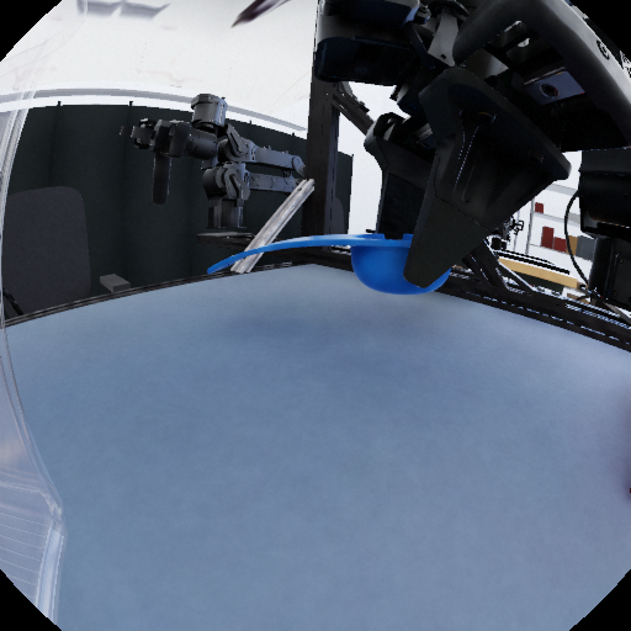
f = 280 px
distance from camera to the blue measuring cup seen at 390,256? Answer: Approximately 10.8 cm.
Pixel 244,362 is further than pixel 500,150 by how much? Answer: Approximately 4.0 cm.
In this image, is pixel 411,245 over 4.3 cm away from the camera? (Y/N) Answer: Y.
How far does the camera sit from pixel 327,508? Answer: Approximately 5.4 cm.
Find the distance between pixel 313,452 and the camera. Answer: Approximately 7.2 cm.
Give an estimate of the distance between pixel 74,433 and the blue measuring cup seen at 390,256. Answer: Approximately 13.3 cm.
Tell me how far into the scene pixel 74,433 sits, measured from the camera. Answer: Approximately 6.0 cm.
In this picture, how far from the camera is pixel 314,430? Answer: Approximately 8.1 cm.
